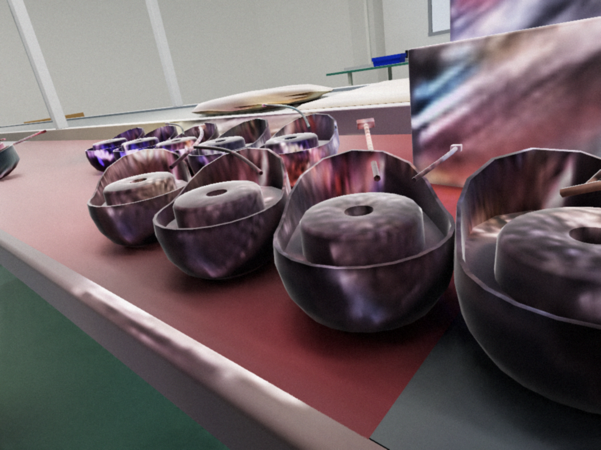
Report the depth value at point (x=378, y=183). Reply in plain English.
Estimated at 19.4 centimetres.
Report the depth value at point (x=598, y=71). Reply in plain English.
Estimated at 19.0 centimetres.
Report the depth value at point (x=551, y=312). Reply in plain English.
Estimated at 9.4 centimetres.
